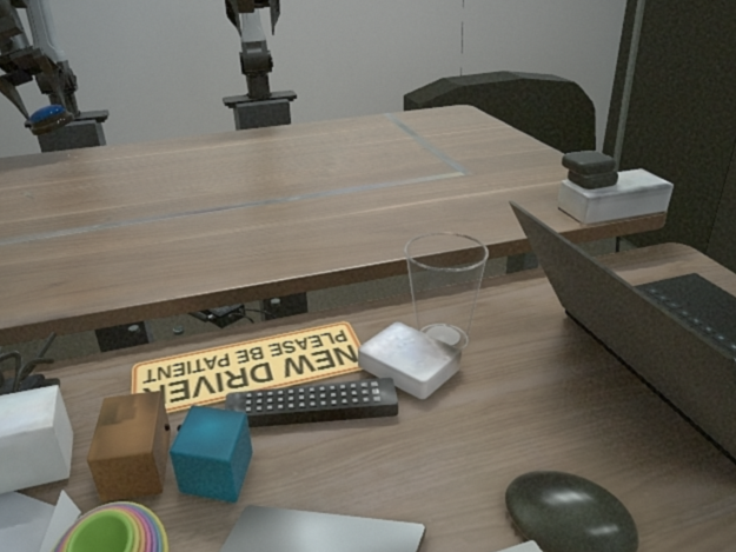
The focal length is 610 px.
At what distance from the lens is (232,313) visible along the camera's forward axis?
5.459ft

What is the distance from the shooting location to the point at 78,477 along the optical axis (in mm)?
566

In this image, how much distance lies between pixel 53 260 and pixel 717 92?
2226 mm

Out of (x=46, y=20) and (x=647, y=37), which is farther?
(x=647, y=37)

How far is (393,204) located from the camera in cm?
98.8

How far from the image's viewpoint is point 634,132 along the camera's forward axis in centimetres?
260.7

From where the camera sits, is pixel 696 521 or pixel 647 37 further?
pixel 647 37

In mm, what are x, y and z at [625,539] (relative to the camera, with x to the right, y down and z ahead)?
(193, 197, 463)

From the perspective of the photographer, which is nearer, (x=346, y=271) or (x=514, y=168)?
(x=346, y=271)

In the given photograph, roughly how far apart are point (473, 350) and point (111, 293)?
456mm

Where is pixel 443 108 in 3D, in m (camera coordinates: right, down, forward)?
(0.185, -0.412, 1.510)

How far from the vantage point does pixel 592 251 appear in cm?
272.9

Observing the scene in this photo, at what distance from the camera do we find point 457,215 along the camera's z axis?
940 mm

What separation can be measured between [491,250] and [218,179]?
1.761 ft

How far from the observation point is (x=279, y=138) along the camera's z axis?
1.336 metres

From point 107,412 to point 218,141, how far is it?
34.45 inches

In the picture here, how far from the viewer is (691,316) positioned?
74.2 centimetres
